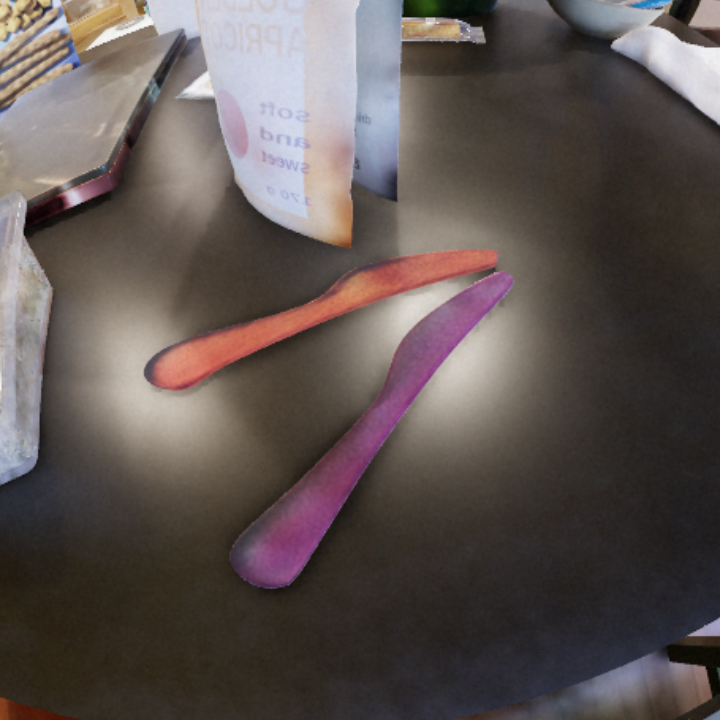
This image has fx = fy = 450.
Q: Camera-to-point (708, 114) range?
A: ~280 mm
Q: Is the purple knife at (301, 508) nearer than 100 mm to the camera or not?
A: Nope
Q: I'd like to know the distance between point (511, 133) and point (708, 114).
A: ~220 mm
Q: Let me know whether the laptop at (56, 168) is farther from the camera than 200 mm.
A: Yep
